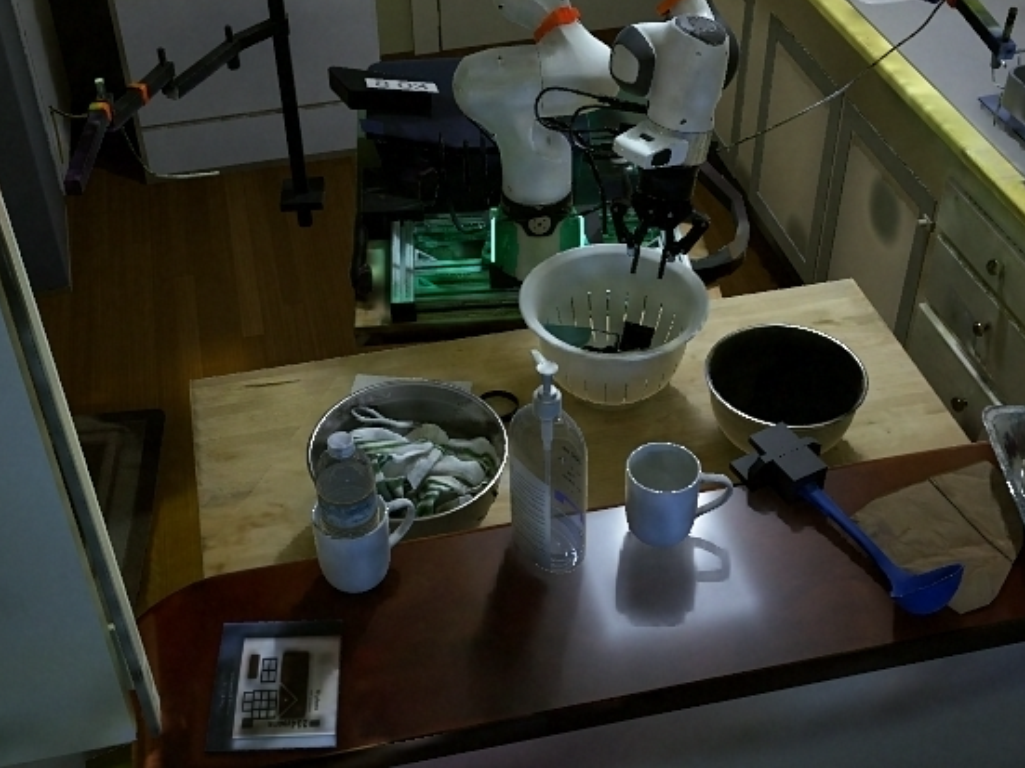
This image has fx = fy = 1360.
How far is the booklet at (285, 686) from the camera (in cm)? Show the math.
True span ≈ 13.1 cm
Edges: (213, 686), (338, 686)
Apparent span = 338 − 213 = 125 px
Depth = focal length × true span ÷ apparent span = 1360 × 13.1 ÷ 125 = 142.5 cm
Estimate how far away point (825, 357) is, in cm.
188.7
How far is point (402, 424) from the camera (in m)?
1.81
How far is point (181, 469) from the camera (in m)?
3.22
